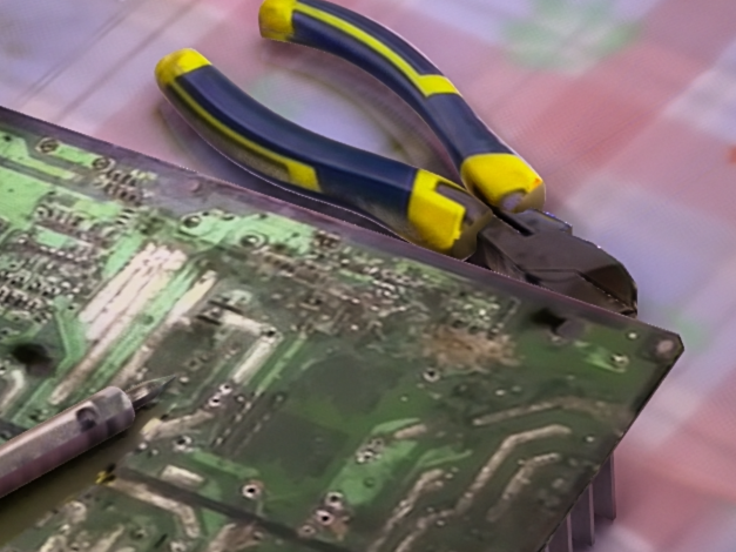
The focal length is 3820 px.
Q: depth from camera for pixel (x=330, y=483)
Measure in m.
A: Approx. 0.898 m.
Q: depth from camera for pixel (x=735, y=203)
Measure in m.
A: Approx. 1.029 m.
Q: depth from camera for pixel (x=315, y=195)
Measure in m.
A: Approx. 1.025 m.
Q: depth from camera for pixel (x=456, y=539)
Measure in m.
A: Approx. 0.882 m.
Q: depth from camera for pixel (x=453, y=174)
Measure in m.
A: Approx. 1.044 m.
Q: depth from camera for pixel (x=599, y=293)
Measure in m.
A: Approx. 0.989 m.
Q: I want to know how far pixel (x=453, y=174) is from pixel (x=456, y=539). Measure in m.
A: Approx. 0.185 m.
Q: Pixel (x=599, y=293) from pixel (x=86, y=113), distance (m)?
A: Approx. 0.171 m.
